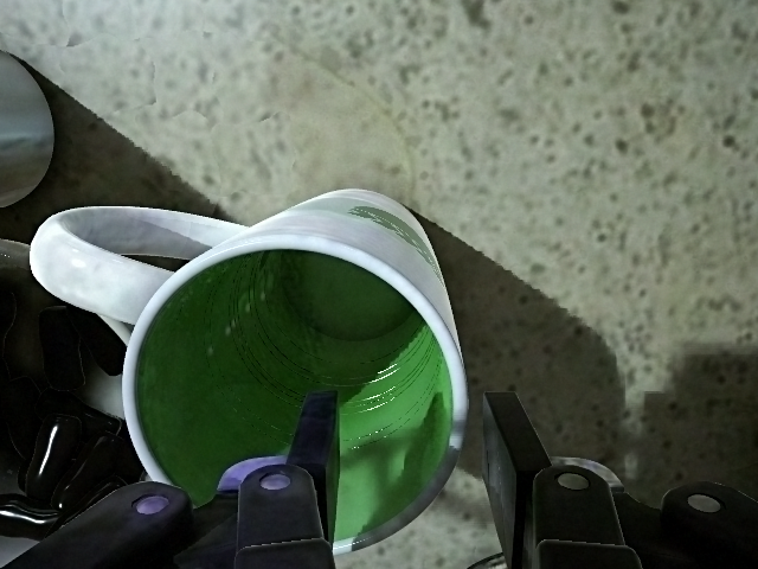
For alignment with pixel (37,144), the direction of travel is left.
For alignment with pixel (612,139), the direction of travel is right.
For alignment with pixel (319,129), the direction of travel is left.
The up/down move of the end effector in its own frame that lines it up with pixel (319,129) is 61 millimetres up.
In the eye-in-hand camera, the up/down gap between the gripper's aim and pixel (612,139) is 58 millimetres up.
